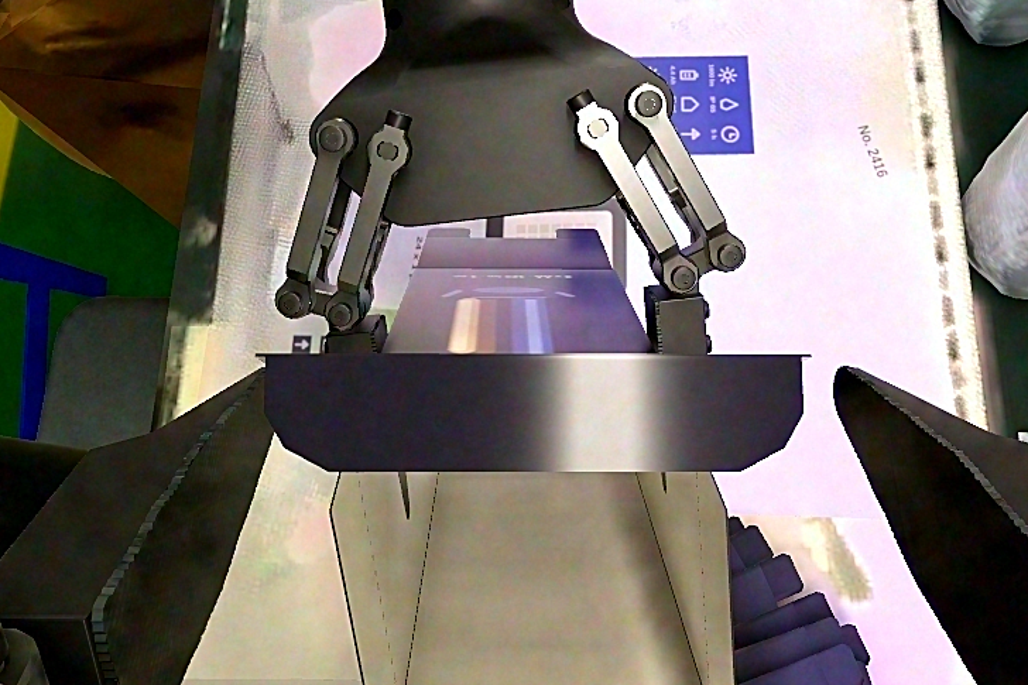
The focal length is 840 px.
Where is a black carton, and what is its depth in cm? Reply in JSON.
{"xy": [500, 435], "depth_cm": 11.0}
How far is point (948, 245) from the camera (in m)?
0.445
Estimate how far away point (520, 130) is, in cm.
21.2
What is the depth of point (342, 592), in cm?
41.2
